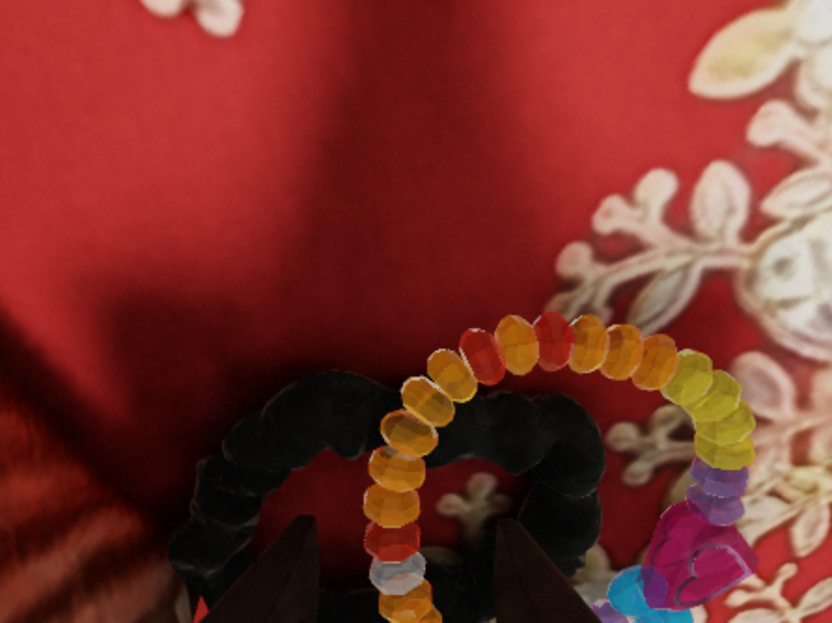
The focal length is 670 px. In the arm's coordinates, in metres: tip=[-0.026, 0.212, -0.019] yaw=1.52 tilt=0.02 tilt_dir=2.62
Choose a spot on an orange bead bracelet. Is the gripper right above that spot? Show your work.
Orange bead bracelet: pixel (704, 534)
Spot straight below the gripper: (406, 490)
Error right in the image ≈ 0.048 m
Error up in the image ≈ -0.001 m
Image right, in the arm's axes = (cos(yaw), sin(yaw)) = (cos(1.52), sin(1.52)) = (0.051, 0.999)
Image up, in the arm's axes = (-sin(yaw), cos(yaw)) = (-0.999, 0.051)
Move = error right × image right + error up × image up = 0.048 × (0.051, 0.999) + (-0.001) × (-0.999, 0.051) = (0.003, 0.048) m
New position = tip + move = (-0.026, 0.212) + (0.003, 0.048) = (-0.023, 0.260) m
Distance to move = √(0.003² + 0.048²) = 0.048 m
Lined up (within 0.02 m)? 0.048 ≥ 0.02, so no
